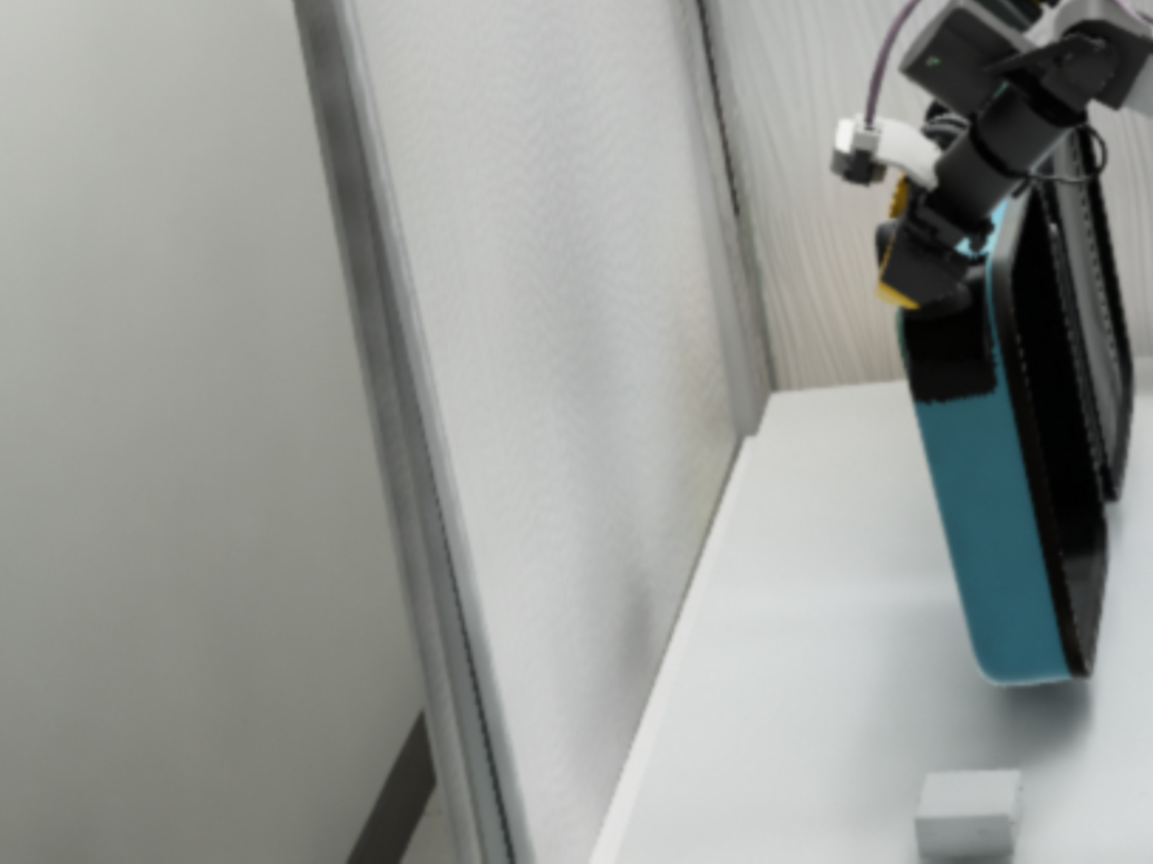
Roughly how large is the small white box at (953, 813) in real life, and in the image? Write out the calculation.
Physical size ≈ 8.6 cm
Edge pixels: (915, 815), (1025, 811)
Size in pixels = sqrt((1025 - 915)^2 + (815 - 811)^2) = 110 px
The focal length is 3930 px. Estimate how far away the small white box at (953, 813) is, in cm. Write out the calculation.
Distance = focal length * physical size / size in pixels = 3930 * 8.6 / 110 = 307.3 cm
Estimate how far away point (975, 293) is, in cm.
297.2
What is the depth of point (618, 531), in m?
3.362
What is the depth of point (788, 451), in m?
3.715
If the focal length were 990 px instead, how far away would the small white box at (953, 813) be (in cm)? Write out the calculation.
Distance = focal length * physical size / size in pixels = 990 * 8.6 / 110 = 77.4 cm
